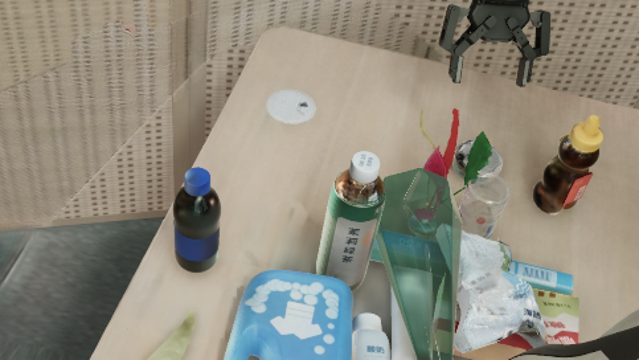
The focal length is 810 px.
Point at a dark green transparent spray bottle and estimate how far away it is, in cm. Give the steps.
Position in the image: (425, 216)
Opposite edges: (411, 346), (423, 169)
Size in pixels = √((423 - 411)² + (346 - 169)²) = 177 px
Physical size ≈ 20.5 cm
Depth = focal length × physical size / size in pixels = 810 × 20.5 / 177 = 93.8 cm
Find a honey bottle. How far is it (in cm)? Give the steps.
Position in the image: (565, 179)
Opposite edges: (546, 166), (585, 188)
Size in pixels = √((585 - 546)² + (188 - 166)²) = 45 px
Physical size ≈ 6.1 cm
Depth = focal length × physical size / size in pixels = 810 × 6.1 / 45 = 109.8 cm
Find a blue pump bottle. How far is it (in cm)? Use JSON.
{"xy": [304, 330], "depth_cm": 89.8}
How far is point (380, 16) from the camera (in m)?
1.533
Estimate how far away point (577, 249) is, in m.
1.091
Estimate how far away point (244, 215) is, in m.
1.080
